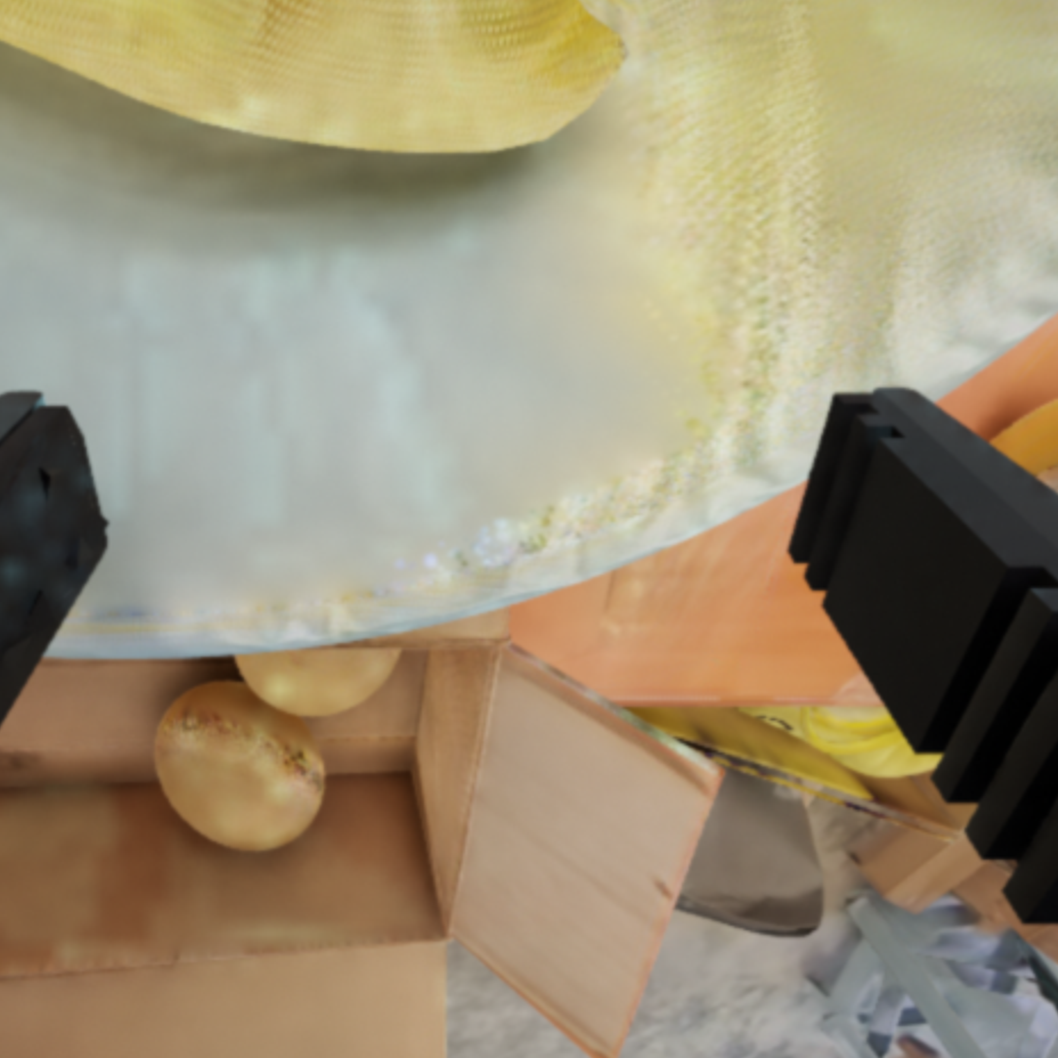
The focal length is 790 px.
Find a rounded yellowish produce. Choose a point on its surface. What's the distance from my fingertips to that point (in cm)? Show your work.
Where the fingertips would meet: at (457, 475), depth ≈ 7.0 cm
Rounded yellowish produce: at (238, 764), depth ≈ 23.1 cm
Ahead = object depth − fingertip depth = 23.1 − 7.0 = 16.1 cm
Right of the fingertips ≈ -6.1 cm
Down from the fingertips ≈ 7.3 cm
Total distance = √(ahead² + right² + down²) = √(16.1² + (-6.1)² + 7.3²) = 18.7 cm
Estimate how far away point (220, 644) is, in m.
0.12
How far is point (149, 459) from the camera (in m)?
0.13
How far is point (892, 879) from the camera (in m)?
1.48
